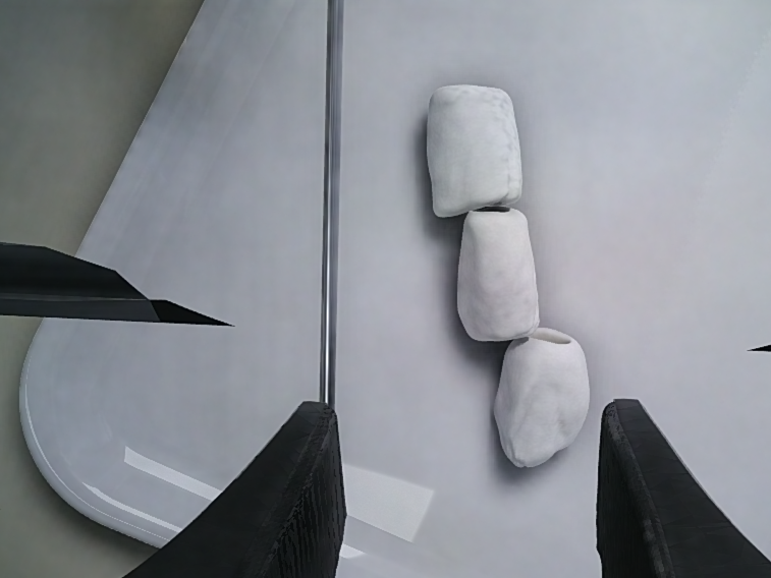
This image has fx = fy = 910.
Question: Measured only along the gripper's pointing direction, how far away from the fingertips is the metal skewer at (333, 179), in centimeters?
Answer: 2.3 cm.

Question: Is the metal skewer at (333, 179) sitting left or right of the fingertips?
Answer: Left.

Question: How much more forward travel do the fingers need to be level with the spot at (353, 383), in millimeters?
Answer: 59 mm.

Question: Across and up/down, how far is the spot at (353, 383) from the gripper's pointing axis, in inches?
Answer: Left by 1.1 in, then down by 1.1 in.

